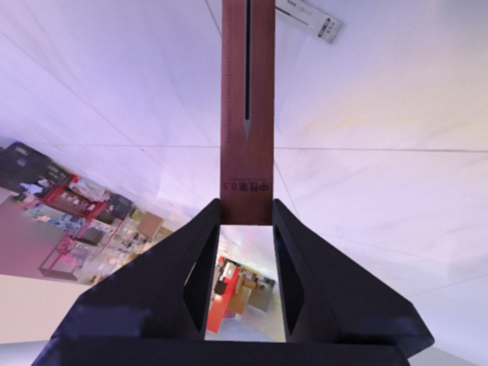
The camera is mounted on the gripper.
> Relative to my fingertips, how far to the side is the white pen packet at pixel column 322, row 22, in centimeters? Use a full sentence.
The left/right displacement of the white pen packet at pixel column 322, row 22 relative to the tool tip is 11.6 cm right.
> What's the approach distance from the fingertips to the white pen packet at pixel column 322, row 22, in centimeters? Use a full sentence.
Projected onto the approach axis, the distance from the fingertips to the white pen packet at pixel column 322, row 22 comes to 31.4 cm.
